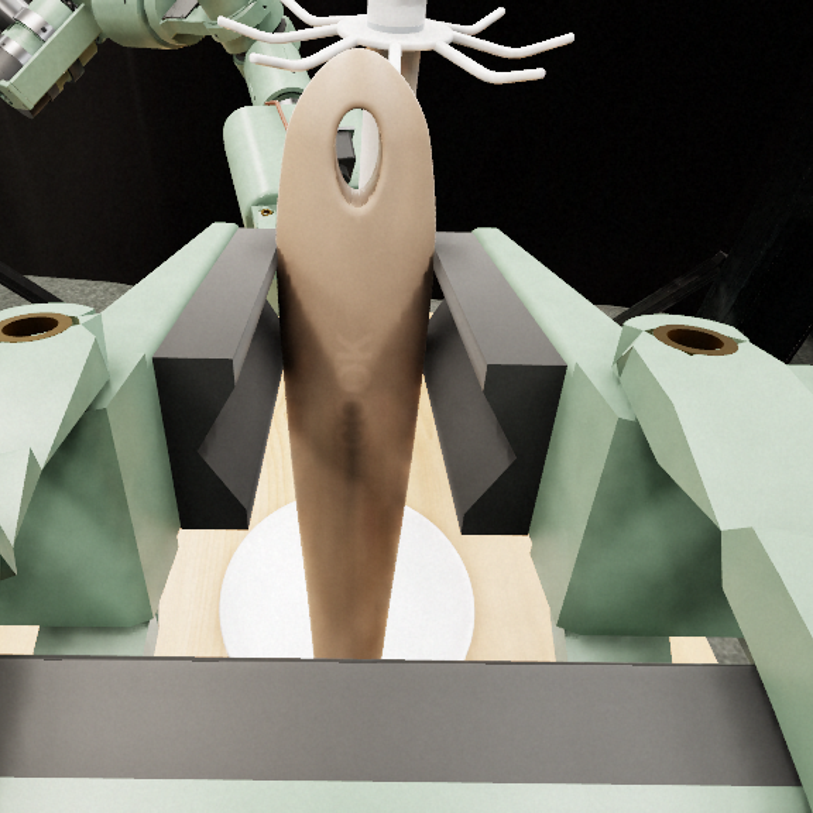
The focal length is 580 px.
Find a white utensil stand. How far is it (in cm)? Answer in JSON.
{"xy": [383, 26], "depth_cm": 18.7}
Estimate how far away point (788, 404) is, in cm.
3.8
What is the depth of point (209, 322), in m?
0.062
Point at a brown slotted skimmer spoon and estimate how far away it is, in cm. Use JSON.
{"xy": [332, 332], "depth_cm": 8.7}
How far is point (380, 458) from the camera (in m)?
0.100
